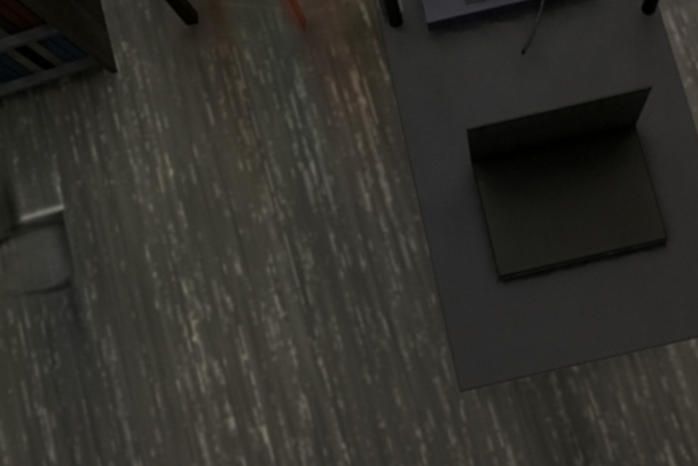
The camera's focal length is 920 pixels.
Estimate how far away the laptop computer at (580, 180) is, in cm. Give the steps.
Actual span ≈ 34.8 cm
Endpoints: (481, 203), (647, 165)
Apparent span = sqrt((647 - 481)^2 + (203 - 165)^2) = 170 px
Depth = focal length * actual span / apparent span = 920 * 34.8 / 170 = 188.3 cm
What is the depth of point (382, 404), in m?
2.71
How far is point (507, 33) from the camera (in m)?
1.99
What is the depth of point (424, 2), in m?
1.97
